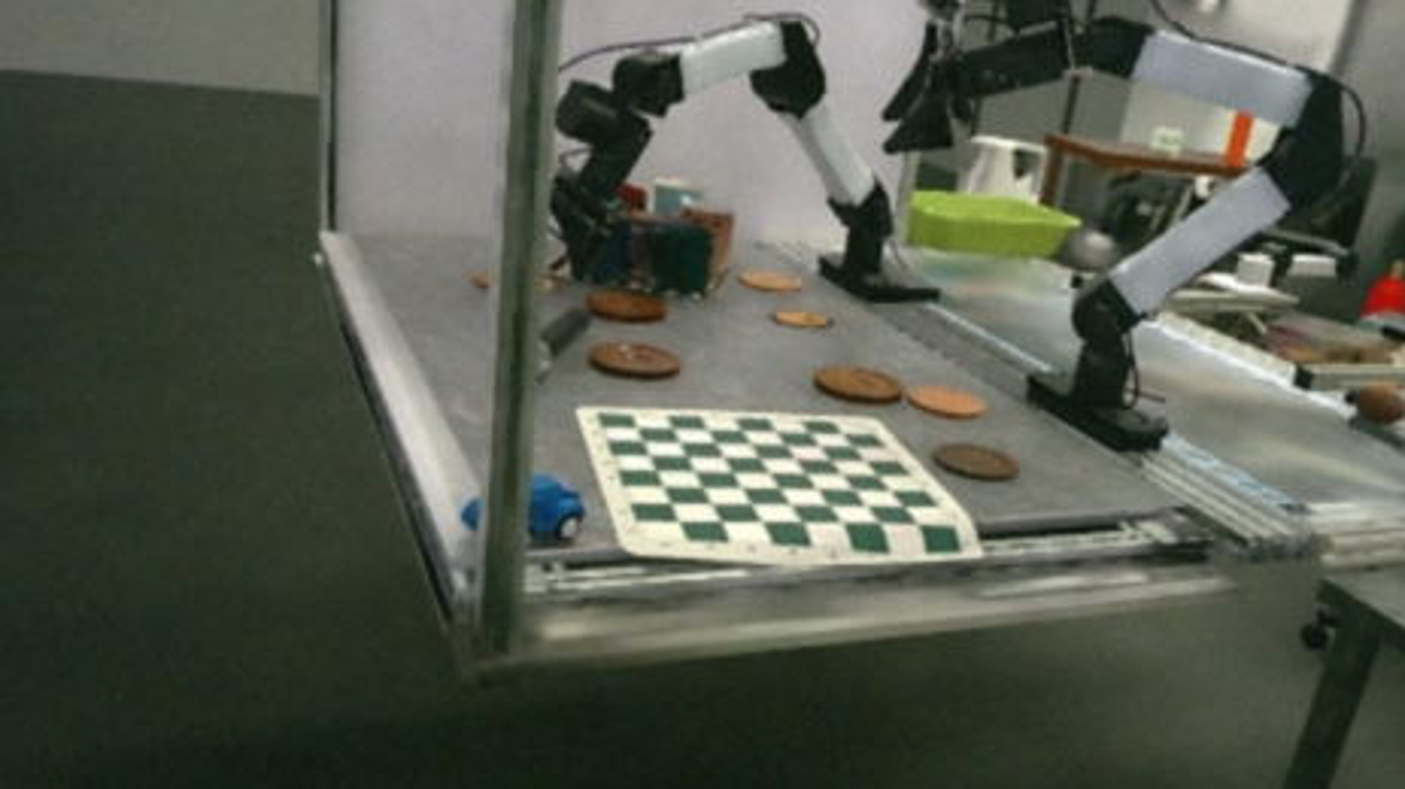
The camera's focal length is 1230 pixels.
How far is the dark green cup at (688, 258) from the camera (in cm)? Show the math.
Actual size ≈ 8.6 cm
Edge pixels: (652, 254), (712, 262)
Size in pixels = sqrt((712 - 652)^2 + (262 - 254)^2) = 61 px
Depth = focal length * actual size / size in pixels = 1230 * 8.6 / 61 = 173.4 cm
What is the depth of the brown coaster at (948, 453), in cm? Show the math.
Actual size ≈ 9.2 cm
Edge pixels: (931, 453), (1019, 471)
Size in pixels = sqrt((1019 - 931)^2 + (471 - 453)^2) = 90 px
Depth = focal length * actual size / size in pixels = 1230 * 9.2 / 90 = 125.7 cm
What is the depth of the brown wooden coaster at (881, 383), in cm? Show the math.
Actual size ≈ 11.2 cm
Edge pixels: (813, 386), (903, 386)
Size in pixels = 903 - 813 = 90 px
Depth = focal length * actual size / size in pixels = 1230 * 11.2 / 90 = 153.1 cm
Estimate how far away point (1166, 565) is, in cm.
121.9
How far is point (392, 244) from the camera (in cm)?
183.5
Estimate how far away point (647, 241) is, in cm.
180.9
